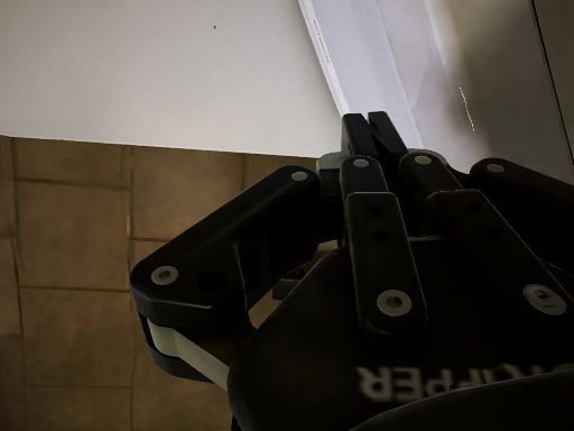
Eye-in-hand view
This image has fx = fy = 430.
The along-axis distance from the fingertips to point x=182, y=71 works out to 30.4 centimetres.
For the fingers to line up with point x=267, y=62, the hand should shift 3.9 centimetres left.
Ignoring sideways offset, point x=127, y=70 is ahead of the fingertips along the approach axis by 30.3 centimetres.
Compared with the fingertips, point x=182, y=71 sits off to the side by 12.8 centimetres left.
